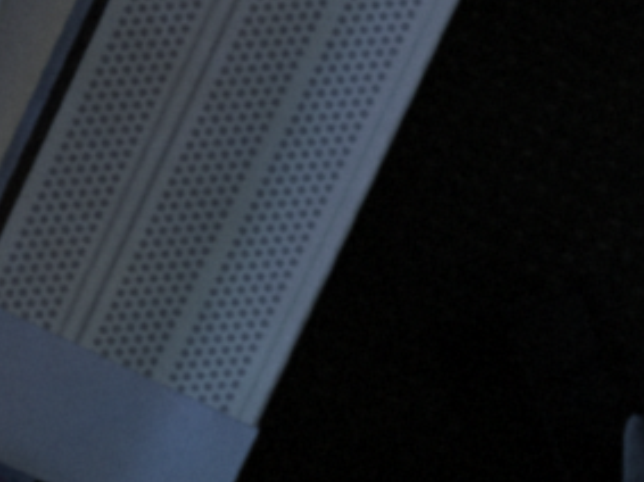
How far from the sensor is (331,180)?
1.210 ft

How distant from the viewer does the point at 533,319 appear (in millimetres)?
934

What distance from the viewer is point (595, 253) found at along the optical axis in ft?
3.32

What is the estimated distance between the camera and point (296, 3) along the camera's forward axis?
1.194 ft

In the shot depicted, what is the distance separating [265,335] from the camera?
0.37 meters

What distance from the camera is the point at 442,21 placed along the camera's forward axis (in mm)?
370

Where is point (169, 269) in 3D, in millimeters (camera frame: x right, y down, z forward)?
(-57, 11, 364)

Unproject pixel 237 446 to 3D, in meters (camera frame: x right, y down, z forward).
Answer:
(-0.032, 0.077, 0.370)

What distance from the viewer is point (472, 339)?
1.00 meters

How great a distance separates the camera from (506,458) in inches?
39.98

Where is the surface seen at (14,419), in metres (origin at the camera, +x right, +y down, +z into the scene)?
(-0.115, 0.067, 0.360)

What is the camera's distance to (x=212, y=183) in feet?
1.19
